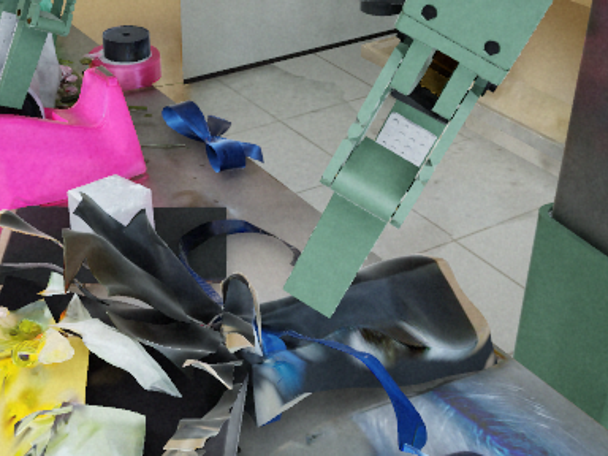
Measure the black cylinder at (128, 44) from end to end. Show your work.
Real size ~ 5.0 cm
Endpoints: (103, 44), (150, 44)
Size in pixels = 150 - 103 = 47 px
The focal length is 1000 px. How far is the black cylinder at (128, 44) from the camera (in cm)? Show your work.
Distance from the camera = focal length * real size / size in pixels = 1000 * 5.0 / 47 = 106.4 cm
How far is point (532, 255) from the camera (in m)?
0.945
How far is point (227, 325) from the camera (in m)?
0.523
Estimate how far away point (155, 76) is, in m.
1.080
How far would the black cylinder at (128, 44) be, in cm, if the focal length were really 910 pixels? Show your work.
Distance from the camera = focal length * real size / size in pixels = 910 * 5.0 / 47 = 96.8 cm
